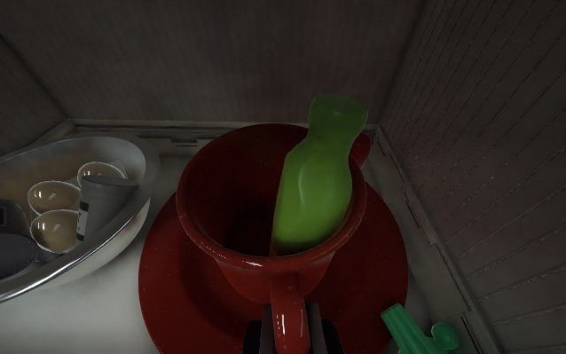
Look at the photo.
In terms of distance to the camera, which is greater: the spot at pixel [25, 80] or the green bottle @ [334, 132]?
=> spot at pixel [25, 80]
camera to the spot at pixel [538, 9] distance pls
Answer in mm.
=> 109
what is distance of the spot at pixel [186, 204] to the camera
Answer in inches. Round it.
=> 3
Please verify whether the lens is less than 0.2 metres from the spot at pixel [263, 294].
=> yep
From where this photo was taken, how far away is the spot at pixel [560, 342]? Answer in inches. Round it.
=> 4
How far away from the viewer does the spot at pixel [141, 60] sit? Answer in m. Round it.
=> 0.24
